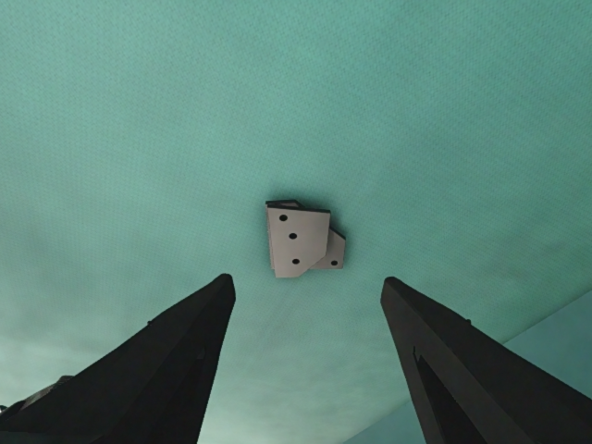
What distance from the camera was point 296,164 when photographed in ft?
0.513

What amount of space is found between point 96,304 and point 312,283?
0.192 m

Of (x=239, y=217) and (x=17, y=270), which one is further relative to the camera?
(x=17, y=270)

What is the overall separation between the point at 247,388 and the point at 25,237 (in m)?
0.276

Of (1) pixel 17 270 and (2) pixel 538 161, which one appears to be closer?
(2) pixel 538 161

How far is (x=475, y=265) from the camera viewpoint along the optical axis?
20.3cm

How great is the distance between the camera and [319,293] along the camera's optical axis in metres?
0.224

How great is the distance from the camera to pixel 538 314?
0.782 feet

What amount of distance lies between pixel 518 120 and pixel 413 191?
0.061m

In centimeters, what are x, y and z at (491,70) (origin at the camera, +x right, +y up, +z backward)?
(9.4, 7.2, -12.8)

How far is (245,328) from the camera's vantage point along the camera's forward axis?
0.836 feet

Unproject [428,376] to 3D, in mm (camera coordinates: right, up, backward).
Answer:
(35, -41, -70)

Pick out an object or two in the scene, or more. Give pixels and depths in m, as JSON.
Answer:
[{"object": "plate", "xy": [306, 240], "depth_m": 0.176}]

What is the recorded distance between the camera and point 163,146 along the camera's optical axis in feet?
0.496

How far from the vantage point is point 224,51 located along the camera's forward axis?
124 mm

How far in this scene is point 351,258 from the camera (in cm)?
20.0

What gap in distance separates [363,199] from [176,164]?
0.117 meters
